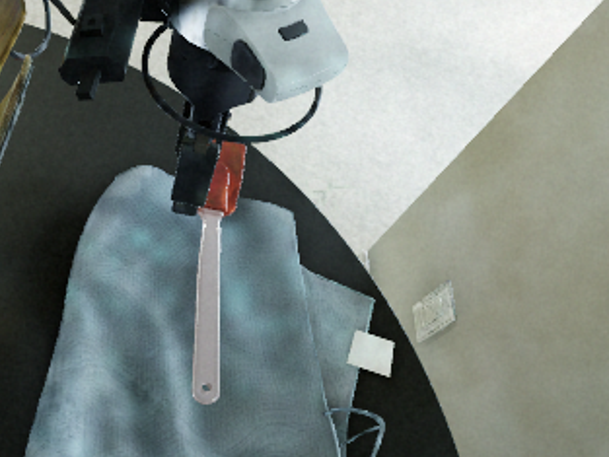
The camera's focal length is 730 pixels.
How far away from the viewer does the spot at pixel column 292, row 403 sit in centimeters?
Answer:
60.5 cm
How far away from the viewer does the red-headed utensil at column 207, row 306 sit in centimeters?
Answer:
57.5 cm
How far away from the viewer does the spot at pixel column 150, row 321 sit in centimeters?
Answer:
60.1 cm
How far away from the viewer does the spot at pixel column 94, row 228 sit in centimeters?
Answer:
62.7 cm
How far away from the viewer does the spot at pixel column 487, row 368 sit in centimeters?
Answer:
114.7 cm
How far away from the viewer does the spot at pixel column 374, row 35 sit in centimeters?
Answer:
208.1 cm
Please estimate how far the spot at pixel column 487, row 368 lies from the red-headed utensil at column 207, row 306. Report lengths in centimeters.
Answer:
68.5 cm
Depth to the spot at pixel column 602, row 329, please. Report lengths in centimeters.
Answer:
95.0 cm
